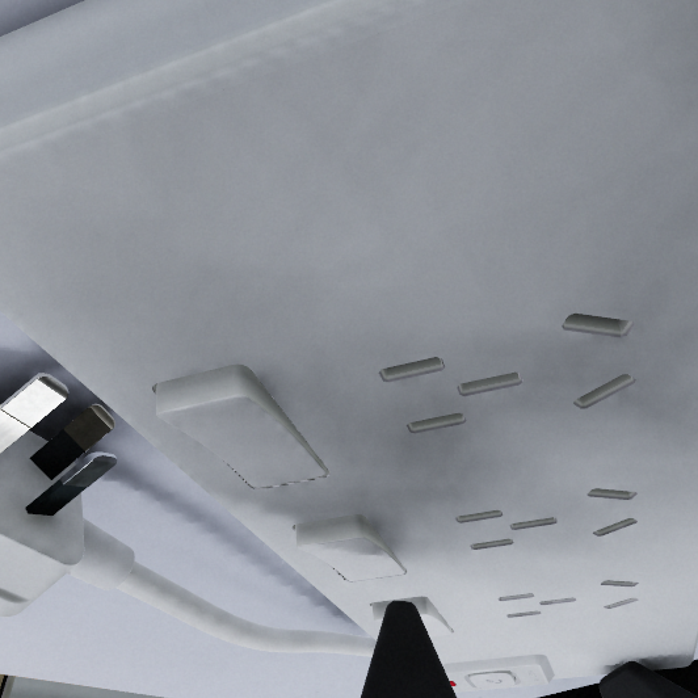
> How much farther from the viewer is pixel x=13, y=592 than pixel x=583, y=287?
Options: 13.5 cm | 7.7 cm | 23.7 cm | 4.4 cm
4.4 cm
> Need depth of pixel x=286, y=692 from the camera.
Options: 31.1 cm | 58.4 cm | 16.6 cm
31.1 cm
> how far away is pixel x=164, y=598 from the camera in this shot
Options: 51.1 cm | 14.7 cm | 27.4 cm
14.7 cm
